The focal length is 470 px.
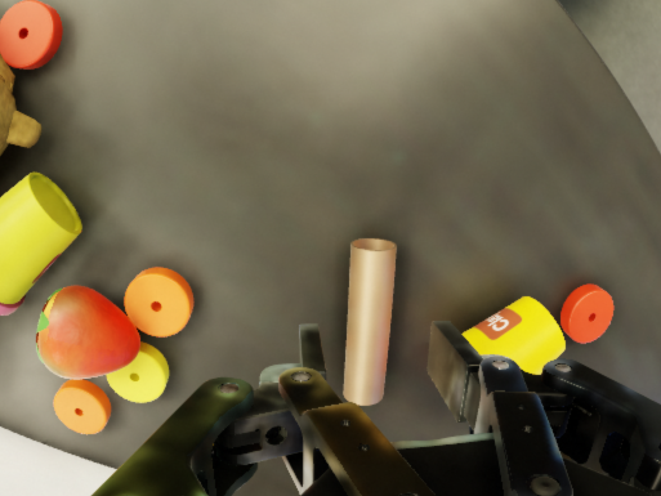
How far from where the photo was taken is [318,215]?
0.725ft

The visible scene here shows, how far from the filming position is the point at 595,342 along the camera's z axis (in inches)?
10.28

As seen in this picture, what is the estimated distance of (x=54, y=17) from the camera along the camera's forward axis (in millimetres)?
172

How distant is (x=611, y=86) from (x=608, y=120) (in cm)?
1.9

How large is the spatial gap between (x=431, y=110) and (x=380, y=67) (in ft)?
0.102

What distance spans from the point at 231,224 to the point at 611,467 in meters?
0.183

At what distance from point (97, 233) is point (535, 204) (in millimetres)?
224

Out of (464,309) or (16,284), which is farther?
(464,309)

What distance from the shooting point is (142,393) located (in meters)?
0.227

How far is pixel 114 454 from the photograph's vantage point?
0.251 meters

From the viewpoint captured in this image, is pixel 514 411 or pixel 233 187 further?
pixel 233 187

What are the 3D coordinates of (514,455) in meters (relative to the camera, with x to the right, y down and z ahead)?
(0.036, 0.039, 0.079)

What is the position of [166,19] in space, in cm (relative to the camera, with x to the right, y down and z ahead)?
(-7.3, -10.5, 18.7)

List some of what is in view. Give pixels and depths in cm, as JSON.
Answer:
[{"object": "yellow cylinder", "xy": [27, 235], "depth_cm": 17.0}, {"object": "red toy", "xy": [74, 324], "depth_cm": 18.3}, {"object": "brown tube", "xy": [366, 369], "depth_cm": 22.3}, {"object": "orange disc", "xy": [153, 296], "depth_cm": 21.2}]

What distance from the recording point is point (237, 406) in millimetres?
106

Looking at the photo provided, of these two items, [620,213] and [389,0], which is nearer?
[389,0]

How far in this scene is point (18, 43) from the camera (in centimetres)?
17.0

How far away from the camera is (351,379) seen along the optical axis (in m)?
0.228
